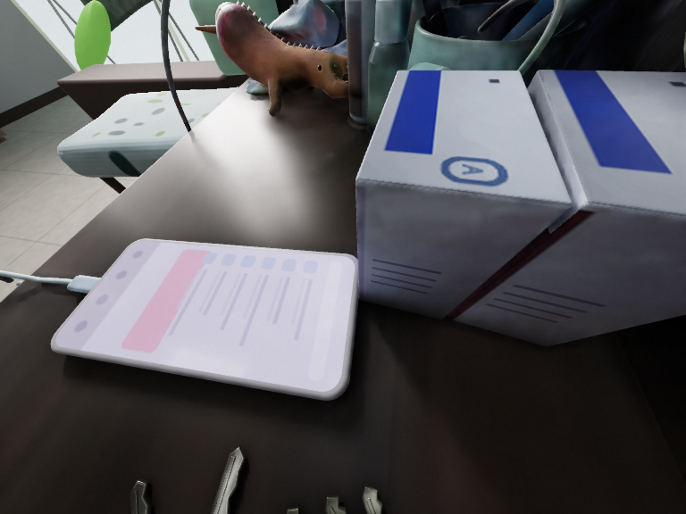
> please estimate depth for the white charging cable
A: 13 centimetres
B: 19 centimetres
A: 13 centimetres
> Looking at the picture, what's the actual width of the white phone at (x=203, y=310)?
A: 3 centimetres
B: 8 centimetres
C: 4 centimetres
B: 8 centimetres
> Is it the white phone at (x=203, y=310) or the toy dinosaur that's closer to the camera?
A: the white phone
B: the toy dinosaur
A: the white phone
